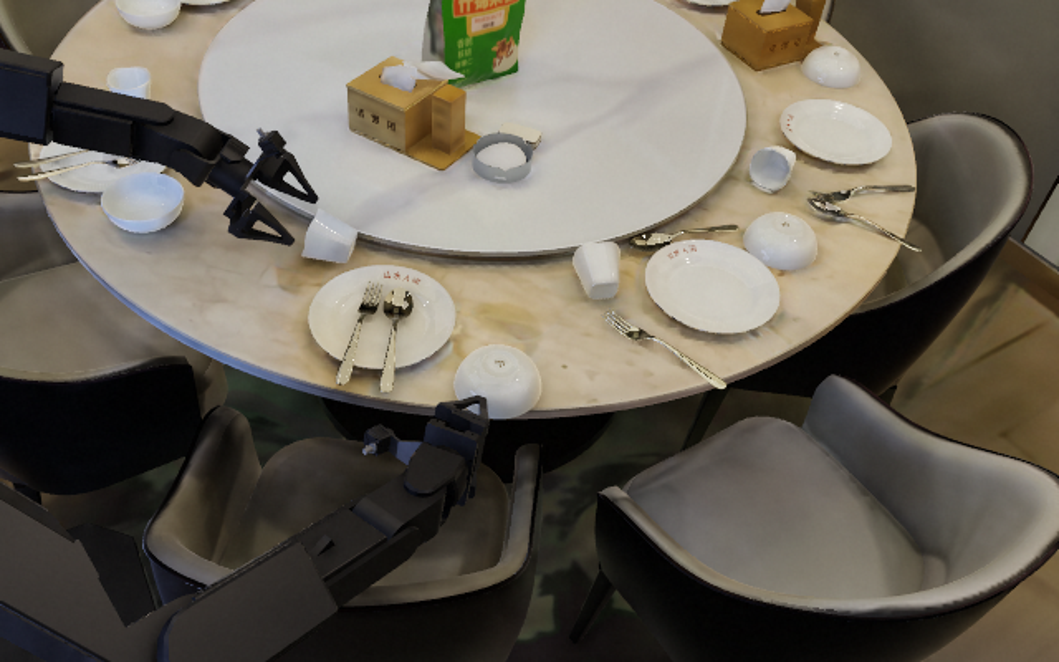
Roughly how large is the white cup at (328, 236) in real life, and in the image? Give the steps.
Actual size: about 7.1 cm
Edges: (307, 231), (355, 243)
Size in the image = sqrt((355 - 307)^2 + (243 - 231)^2) = 49 px
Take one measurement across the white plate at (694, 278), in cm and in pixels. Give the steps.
Actual size: about 20.3 cm
Edges: (647, 287), (779, 287)
Size in the image = 779 - 647 = 132 px
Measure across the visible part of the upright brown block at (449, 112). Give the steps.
Actual size: about 11.3 cm
Edges: (449, 84), (449, 155)
Size in the image = 155 - 84 = 71 px
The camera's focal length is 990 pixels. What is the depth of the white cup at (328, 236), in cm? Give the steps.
Depth = focal length * actual size / size in the image = 990 * 7.1 / 49 = 143.4 cm
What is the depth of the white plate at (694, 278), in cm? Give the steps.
Depth = focal length * actual size / size in the image = 990 * 20.3 / 132 = 152.2 cm
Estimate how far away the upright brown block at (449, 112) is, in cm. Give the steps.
Depth = focal length * actual size / size in the image = 990 * 11.3 / 71 = 157.6 cm
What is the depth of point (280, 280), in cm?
145.2
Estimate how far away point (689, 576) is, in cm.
136.6
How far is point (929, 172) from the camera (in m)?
2.029
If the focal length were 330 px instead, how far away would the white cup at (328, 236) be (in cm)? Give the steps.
Depth = focal length * actual size / size in the image = 330 * 7.1 / 49 = 47.8 cm
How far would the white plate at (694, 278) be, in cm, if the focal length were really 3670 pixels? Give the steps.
Depth = focal length * actual size / size in the image = 3670 * 20.3 / 132 = 564.4 cm
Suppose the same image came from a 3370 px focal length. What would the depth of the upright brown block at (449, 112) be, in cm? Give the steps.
Depth = focal length * actual size / size in the image = 3370 * 11.3 / 71 = 536.4 cm
